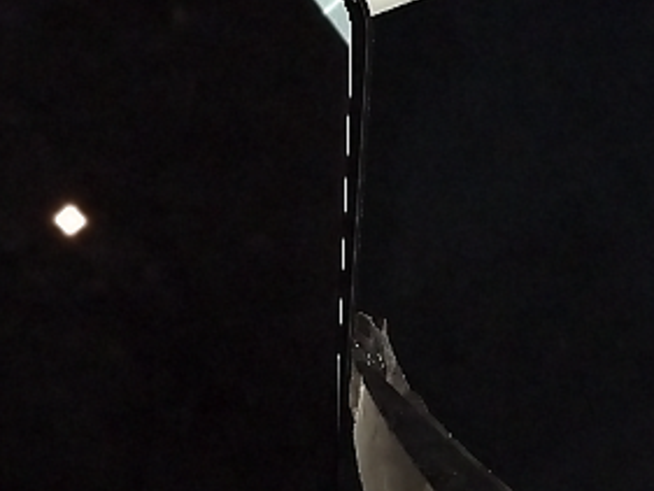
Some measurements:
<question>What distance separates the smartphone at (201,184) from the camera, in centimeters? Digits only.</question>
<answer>9.1</answer>
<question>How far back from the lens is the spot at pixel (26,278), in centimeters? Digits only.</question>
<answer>8.4</answer>
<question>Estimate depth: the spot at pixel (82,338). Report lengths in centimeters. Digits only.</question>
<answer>8.9</answer>
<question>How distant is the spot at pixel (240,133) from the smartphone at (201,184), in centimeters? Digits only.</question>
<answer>1.1</answer>
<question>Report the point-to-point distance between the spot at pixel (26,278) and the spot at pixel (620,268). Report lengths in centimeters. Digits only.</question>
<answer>16.0</answer>
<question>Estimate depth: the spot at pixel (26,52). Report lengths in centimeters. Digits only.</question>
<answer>7.8</answer>
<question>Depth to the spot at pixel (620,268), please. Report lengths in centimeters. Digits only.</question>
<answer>17.2</answer>
